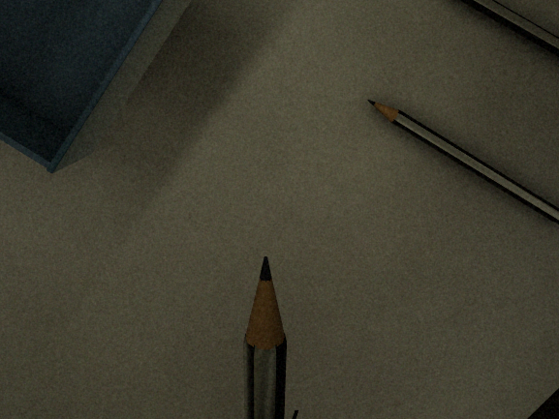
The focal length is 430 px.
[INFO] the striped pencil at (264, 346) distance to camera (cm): 8
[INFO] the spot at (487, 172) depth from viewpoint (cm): 23
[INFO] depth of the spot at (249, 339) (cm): 8
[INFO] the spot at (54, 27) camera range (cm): 15
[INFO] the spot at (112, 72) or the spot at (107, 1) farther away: spot at (107, 1)
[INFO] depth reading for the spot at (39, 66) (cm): 15
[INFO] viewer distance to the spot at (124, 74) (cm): 13
